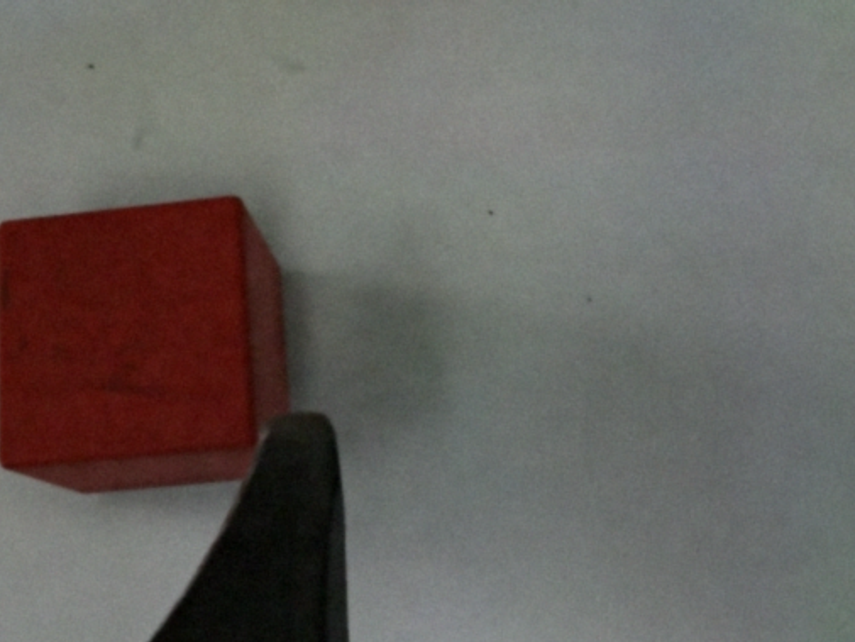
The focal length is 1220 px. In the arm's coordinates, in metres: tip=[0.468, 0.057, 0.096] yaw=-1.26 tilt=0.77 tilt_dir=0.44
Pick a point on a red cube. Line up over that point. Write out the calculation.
Red cube: pixel (144, 368)
Spot straight below the gripper: (612, 544)
Gap right in the picture: about -0.087 m
Gap up in the picture: about 0.036 m
Picture right, in the arm's axes = (cos(yaw), sin(yaw)) = (cos(-1.26), sin(-1.26)) = (0.306, -0.952)
Picture up, in the arm's axes = (-sin(yaw), cos(yaw)) = (0.952, 0.306)
Move = gap right * picture right + gap up * picture up = -0.087 * (0.306, -0.952) + 0.036 * (0.952, 0.306) = (0.008, 0.094) m
Goal = tip + move = (0.468, 0.057) + (0.008, 0.094) = (0.476, 0.151) m
Distance to move = sqrt(0.008^2 + 0.094^2) = 0.094 m
Lined up before moving (within 0.02 m)? 0.094 >= 0.02, so no
